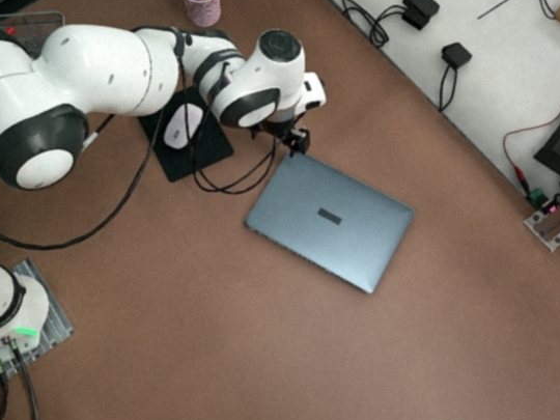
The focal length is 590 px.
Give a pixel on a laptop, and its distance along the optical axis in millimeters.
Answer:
(297, 220), 1254 millimeters

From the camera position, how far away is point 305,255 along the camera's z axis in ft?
4.03

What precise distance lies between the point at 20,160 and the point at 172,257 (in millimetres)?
625

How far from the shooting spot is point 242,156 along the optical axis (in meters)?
1.32

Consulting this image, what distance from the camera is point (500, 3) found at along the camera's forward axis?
1.49 metres

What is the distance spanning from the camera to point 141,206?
127.5 centimetres

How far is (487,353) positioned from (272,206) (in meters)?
0.52

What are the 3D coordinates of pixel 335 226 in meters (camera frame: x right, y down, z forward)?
(0.117, 0.035, 1.251)

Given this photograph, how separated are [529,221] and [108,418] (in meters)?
0.95

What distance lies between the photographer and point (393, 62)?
1431mm

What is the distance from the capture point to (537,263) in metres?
1.25

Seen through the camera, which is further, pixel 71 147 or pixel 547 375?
pixel 547 375

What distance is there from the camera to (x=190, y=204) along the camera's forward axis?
1.28 metres

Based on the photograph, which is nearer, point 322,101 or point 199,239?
point 322,101

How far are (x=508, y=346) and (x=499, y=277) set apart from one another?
0.14 metres

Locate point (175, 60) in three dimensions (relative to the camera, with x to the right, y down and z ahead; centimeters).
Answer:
(-14.3, -20.5, 79.9)

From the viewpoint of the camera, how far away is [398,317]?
3.950ft
